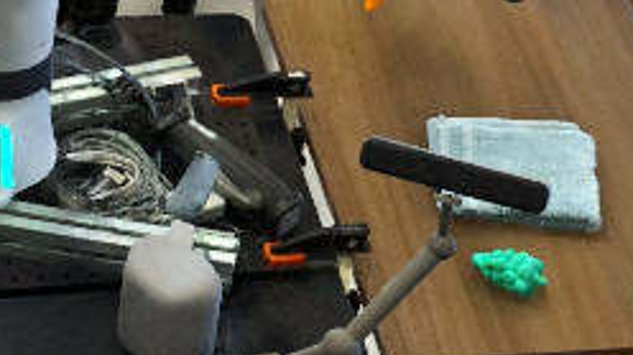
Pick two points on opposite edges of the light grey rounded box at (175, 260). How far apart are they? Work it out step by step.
Physical size ≈ 7.9 cm
Edges: (127, 255), (211, 265)
Size in the image = √((211 − 127)² + (265 − 255)²) = 85 px
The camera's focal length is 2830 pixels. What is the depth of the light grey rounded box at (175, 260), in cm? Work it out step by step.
Distance from the camera = focal length × physical size ÷ size in the image = 2830 × 7.9 ÷ 85 = 263.0 cm
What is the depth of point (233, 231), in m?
2.885
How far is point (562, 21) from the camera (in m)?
3.358
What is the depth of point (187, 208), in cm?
273.9
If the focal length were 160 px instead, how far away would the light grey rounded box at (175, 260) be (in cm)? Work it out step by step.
Distance from the camera = focal length × physical size ÷ size in the image = 160 × 7.9 ÷ 85 = 14.9 cm
